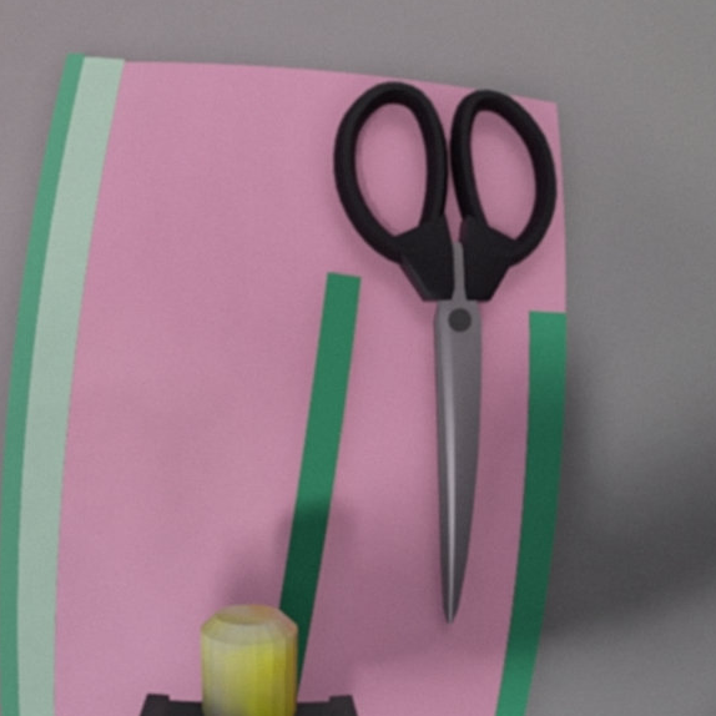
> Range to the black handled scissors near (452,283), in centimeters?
About 15.0cm.
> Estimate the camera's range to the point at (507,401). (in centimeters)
15.8cm, roughly.
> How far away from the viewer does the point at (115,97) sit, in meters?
0.148m.
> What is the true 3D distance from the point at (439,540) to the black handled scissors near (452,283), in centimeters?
My estimate is 6.6cm.
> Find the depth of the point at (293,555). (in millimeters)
Approximately 146mm.
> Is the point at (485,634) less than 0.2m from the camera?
yes
